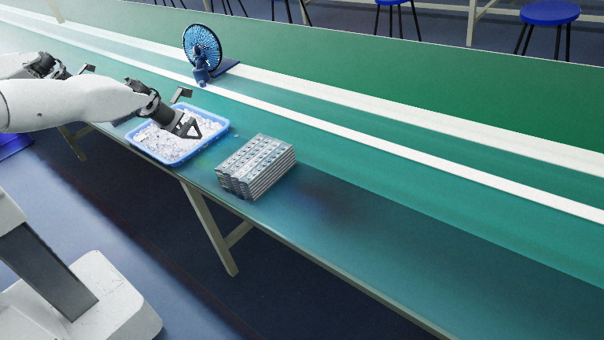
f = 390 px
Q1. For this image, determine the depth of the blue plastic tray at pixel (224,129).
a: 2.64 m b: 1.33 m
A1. b

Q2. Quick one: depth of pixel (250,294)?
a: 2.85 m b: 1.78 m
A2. b

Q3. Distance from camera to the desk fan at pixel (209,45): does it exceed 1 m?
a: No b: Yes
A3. b

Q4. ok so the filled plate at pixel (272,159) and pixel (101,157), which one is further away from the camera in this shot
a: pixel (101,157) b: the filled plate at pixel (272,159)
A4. a

